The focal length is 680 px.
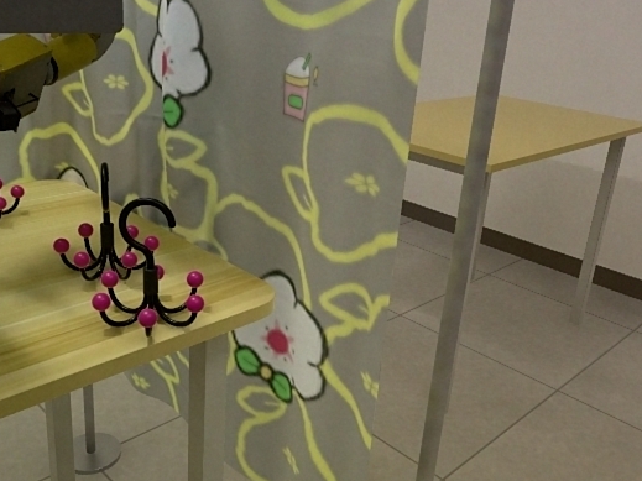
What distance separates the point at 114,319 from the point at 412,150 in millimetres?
1094

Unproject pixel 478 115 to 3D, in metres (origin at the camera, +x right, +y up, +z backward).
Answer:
(0.160, 0.127, -0.693)

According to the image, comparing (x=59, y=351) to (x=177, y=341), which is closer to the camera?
(x=59, y=351)

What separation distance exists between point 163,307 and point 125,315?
0.045 metres

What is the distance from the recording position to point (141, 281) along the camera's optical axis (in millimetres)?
846

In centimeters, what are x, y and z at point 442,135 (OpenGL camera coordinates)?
(32.4, 28.1, -181.3)

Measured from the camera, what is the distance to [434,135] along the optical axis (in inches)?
71.08

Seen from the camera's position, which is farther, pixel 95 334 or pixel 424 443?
pixel 424 443

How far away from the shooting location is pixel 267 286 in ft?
2.828

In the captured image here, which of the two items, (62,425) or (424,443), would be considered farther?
(62,425)

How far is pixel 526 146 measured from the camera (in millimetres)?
1761

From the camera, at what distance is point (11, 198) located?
1.092 m

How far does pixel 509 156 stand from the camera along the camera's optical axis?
1.642 m

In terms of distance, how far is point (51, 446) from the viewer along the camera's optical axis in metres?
1.303

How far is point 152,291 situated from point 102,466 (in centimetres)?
101.6

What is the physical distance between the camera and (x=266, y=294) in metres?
0.839

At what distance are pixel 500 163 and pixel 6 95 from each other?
3.714ft
